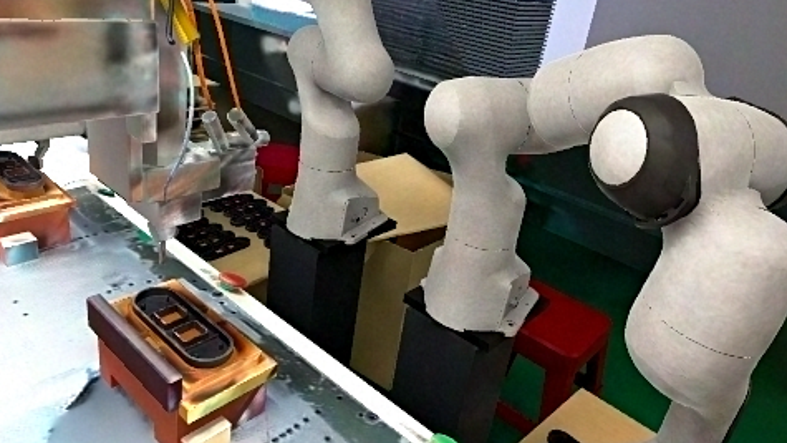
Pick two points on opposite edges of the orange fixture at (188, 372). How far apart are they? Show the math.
Physical span ≈ 18.0 cm
Edges: (117, 298), (239, 426)
Span in the image = √((239 - 117)² + (426 - 298)²) = 177 px
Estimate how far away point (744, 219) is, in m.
0.486
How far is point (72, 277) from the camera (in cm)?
76.3
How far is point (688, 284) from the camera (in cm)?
50.1
